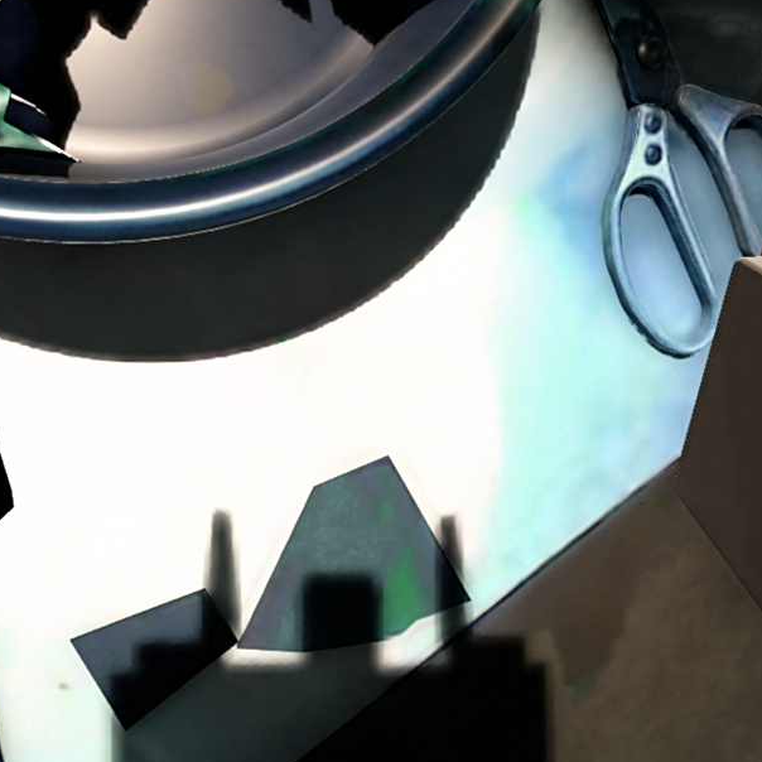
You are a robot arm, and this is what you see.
Getting the TCP in line with pixel (212, 70) takes 4.0 centimetres to the left and 1.6 centimetres up.
To grasp pixel (263, 207), the jaws have to slide left.
Looking down the gripper's axis, the fingertips are behind pixel (212, 70) by 18.8 centimetres.
